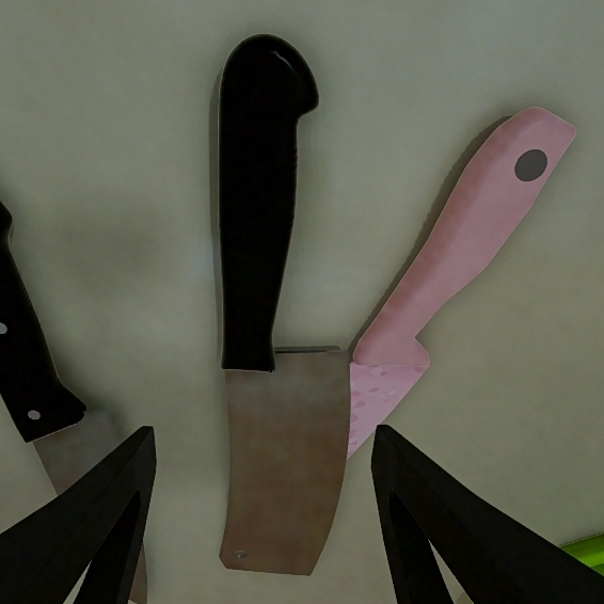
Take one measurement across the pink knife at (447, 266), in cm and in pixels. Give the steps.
Actual size: about 15.4 cm
Opposite edges: (350, 420), (547, 109)
Size in pixels = sqrt((547 - 350)^2 + (420 - 109)^2) = 368 px
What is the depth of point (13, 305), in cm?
17.4
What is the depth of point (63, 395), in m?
0.200
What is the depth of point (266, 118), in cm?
13.7
